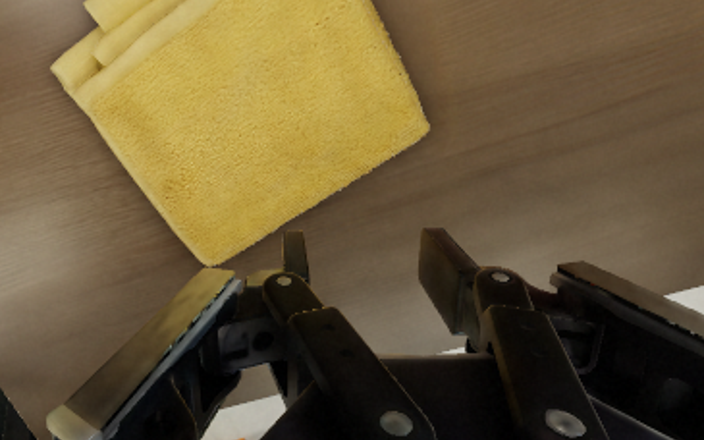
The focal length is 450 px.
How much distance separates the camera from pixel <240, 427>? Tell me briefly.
That's 1350 mm.
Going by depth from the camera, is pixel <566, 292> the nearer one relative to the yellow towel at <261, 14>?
yes
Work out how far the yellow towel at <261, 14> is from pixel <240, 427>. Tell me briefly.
That's roughly 1356 mm.
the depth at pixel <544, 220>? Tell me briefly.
I'd estimate 365 mm.
